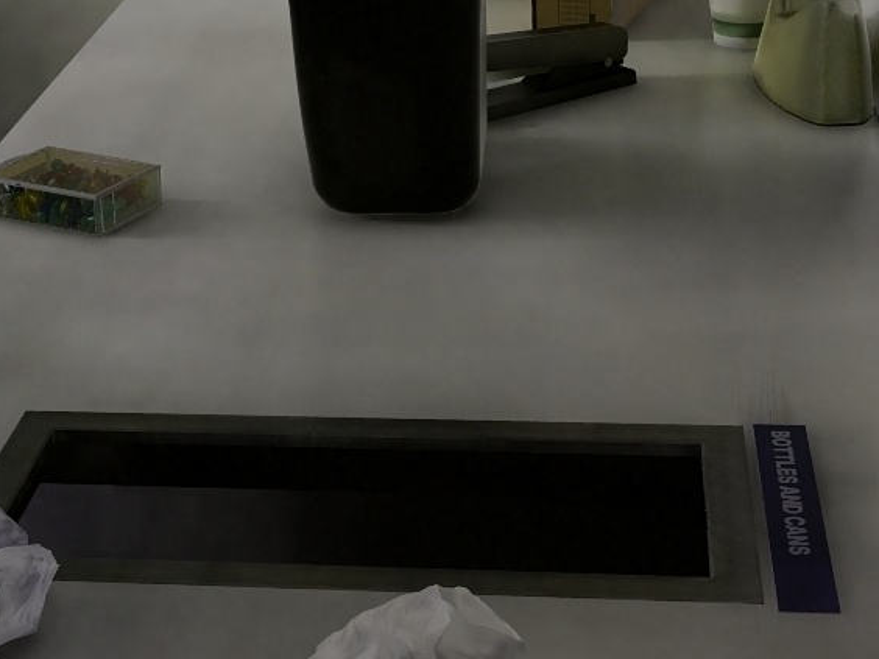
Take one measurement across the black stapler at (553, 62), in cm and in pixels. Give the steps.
True size ≈ 5.5 cm
Edge pixels: (547, 28), (562, 104)
Size in pixels = √((562 − 547)² + (104 − 28)²) = 77 px
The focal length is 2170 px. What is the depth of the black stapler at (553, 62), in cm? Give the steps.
Depth = focal length × true size / size in pixels = 2170 × 5.5 / 77 = 155.0 cm
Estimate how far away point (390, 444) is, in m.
1.034
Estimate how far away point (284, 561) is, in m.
1.213
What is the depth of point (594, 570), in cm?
118.7
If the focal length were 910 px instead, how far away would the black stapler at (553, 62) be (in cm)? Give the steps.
Depth = focal length × true size / size in pixels = 910 × 5.5 / 77 = 65.0 cm
